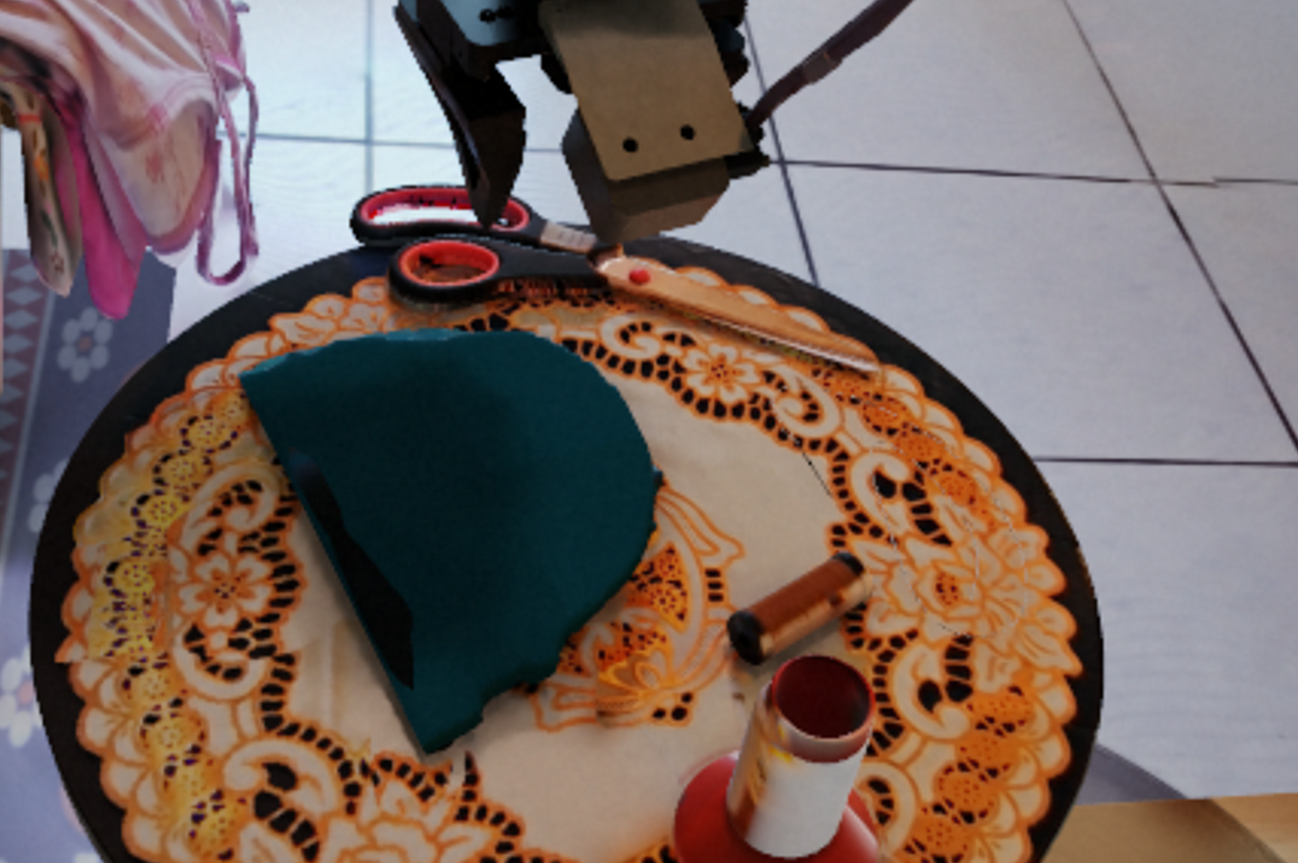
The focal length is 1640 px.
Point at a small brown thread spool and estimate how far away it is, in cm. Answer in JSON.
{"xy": [782, 615], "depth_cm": 62.9}
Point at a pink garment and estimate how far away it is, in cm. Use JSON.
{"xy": [144, 113], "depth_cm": 85.7}
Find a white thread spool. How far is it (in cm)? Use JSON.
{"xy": [749, 837], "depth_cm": 56.2}
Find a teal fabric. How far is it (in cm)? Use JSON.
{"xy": [439, 566], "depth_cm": 64.2}
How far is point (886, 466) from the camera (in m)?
0.715
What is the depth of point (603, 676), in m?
0.630
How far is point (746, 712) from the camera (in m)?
0.625
